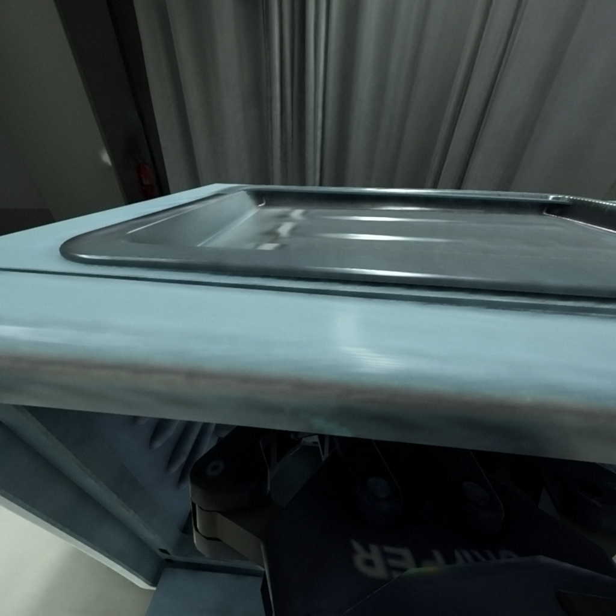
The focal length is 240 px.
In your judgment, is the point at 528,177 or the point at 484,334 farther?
the point at 528,177

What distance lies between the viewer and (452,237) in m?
0.106

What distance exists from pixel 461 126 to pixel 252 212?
1.414 m

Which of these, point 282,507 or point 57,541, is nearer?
point 282,507

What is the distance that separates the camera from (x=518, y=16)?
85.8cm

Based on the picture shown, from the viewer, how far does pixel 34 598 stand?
5.51 inches

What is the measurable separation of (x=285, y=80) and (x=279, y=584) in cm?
187.1

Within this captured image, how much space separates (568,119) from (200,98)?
1.771 m

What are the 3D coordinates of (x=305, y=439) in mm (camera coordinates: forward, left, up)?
(161, 2, -90)

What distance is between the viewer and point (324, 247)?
9.0 centimetres

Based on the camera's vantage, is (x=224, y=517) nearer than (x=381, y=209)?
Yes

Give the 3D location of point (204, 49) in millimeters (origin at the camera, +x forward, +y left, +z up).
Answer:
(1323, 584, 1456)

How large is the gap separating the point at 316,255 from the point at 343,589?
0.223ft

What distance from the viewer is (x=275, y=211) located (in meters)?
0.154

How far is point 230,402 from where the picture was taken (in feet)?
0.106

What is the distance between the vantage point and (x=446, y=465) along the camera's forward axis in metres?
0.070

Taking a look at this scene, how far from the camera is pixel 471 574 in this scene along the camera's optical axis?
0.032 metres

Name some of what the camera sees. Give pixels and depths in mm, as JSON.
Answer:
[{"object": "silver ridged tray", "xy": [180, 240], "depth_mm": 82}]
